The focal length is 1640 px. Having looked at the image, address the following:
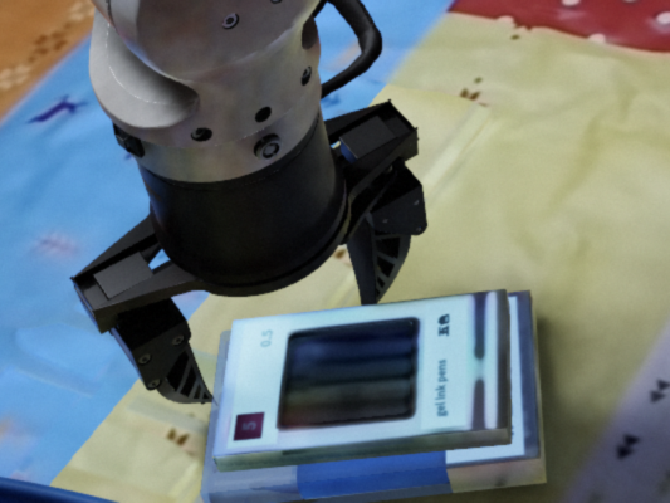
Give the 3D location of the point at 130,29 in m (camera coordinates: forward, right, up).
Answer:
(0.483, -0.060, 0.065)

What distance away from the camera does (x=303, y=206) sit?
0.601m

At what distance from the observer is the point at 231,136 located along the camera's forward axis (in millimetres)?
546

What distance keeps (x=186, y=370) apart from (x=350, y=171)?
4.28 inches

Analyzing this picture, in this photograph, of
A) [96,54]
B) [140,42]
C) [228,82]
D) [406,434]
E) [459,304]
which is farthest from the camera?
[459,304]

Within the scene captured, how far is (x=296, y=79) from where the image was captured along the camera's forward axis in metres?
0.547

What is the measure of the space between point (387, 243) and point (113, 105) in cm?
18.3

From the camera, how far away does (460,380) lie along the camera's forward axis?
2.188 feet

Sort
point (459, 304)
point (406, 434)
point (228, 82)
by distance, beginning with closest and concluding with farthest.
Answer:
point (228, 82), point (406, 434), point (459, 304)

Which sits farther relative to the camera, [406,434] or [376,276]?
[376,276]

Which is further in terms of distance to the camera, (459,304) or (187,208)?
(459,304)

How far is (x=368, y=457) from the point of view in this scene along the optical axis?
662 mm

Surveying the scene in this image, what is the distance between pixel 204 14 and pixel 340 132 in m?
0.191

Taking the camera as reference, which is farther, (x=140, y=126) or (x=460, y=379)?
(x=460, y=379)

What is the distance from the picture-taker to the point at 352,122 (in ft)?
2.181

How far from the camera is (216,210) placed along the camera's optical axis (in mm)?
586

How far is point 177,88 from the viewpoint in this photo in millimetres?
550

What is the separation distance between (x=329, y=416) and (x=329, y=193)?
10.5 cm

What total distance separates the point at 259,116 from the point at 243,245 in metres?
0.069

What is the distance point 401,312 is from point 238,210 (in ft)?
0.456

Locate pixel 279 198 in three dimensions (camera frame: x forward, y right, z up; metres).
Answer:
(0.589, -0.020, 0.019)

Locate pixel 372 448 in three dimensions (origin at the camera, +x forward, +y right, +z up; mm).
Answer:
(657, 15, -79)

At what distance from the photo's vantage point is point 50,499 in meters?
0.626
